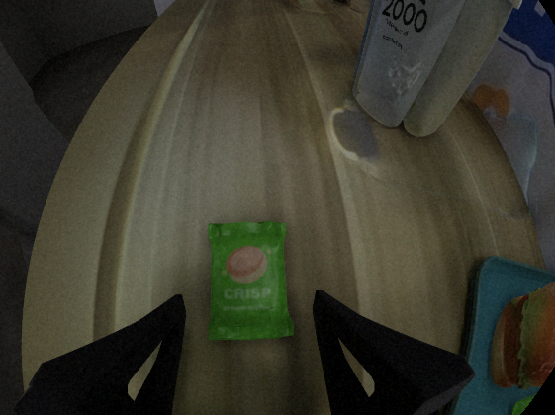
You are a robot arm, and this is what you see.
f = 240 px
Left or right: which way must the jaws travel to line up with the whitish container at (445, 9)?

Easy: right.

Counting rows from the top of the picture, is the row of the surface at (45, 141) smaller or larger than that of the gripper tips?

The row number is smaller for the surface at (45, 141).

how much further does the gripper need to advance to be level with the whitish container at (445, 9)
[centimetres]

Around 3.4 centimetres forward.

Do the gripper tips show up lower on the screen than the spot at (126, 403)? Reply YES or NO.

NO.

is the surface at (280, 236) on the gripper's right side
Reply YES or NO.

YES

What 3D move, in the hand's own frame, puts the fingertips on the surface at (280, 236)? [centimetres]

Go 2.0 centimetres to the right, 1.2 centimetres up and 4.7 centimetres forward.

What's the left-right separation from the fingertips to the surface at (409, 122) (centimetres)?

It comes to 15.6 centimetres to the right.

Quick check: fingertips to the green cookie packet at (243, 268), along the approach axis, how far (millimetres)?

That'd be 30 millimetres.

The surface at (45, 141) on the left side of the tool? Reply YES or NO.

YES

